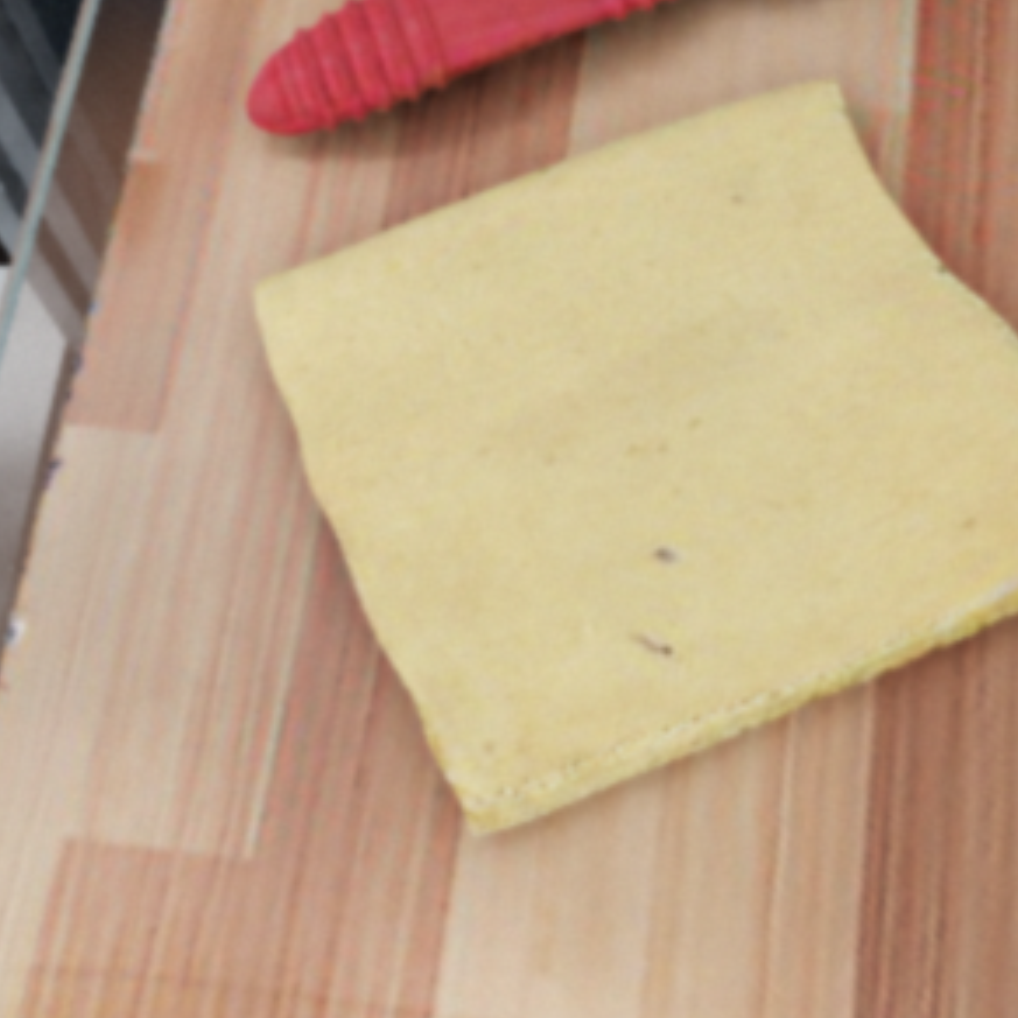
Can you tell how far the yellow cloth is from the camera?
24.4 centimetres
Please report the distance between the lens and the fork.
27.1 centimetres
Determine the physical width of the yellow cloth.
11.4 centimetres
